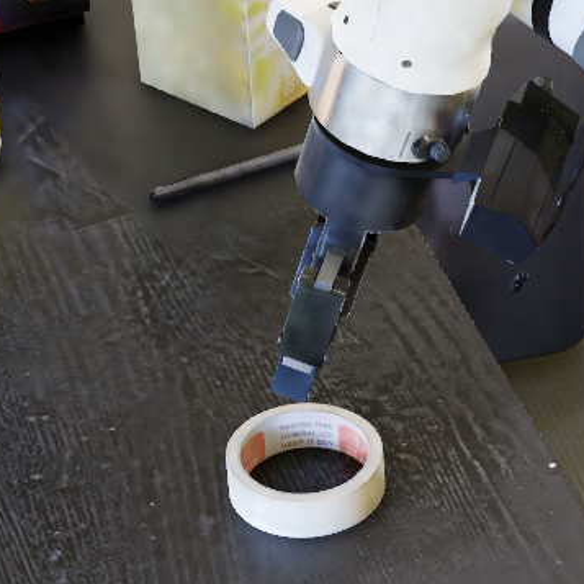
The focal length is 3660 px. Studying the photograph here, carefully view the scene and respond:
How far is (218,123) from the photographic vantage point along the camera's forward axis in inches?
102.39

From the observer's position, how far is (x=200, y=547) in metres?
2.227

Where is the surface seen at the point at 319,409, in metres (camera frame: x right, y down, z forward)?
(0.017, 0.073, 2.280)

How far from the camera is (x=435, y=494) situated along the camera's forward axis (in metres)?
2.251

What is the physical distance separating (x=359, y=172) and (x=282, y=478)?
0.359 metres

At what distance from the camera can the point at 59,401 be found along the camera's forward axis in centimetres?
235.4

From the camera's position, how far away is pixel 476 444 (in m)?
2.288

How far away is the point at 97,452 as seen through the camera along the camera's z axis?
7.576 feet

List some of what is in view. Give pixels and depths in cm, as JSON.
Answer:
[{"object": "dark thin stick", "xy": [179, 188], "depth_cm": 252.6}]

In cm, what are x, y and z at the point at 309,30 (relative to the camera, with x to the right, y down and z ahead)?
(1.0, -14.1, 197.4)

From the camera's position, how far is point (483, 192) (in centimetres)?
194.6

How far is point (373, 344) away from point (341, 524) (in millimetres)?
188

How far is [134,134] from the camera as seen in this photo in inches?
102.23
